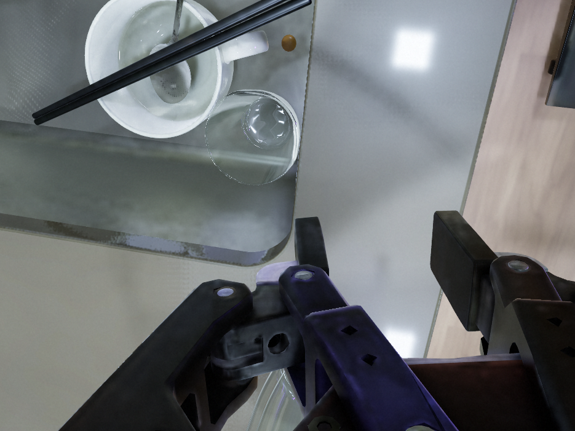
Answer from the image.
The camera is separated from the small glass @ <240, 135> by 45.5 cm.
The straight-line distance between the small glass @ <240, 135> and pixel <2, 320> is 23.7 cm.
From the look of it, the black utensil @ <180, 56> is 37.7 cm from the camera.
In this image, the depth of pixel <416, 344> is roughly 32.7 cm.
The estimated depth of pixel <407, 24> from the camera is 25.4 cm.
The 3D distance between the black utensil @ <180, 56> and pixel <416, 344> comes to 26.0 cm.
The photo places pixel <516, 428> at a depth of 8.0 cm.
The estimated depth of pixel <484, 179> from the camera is 120.1 cm.
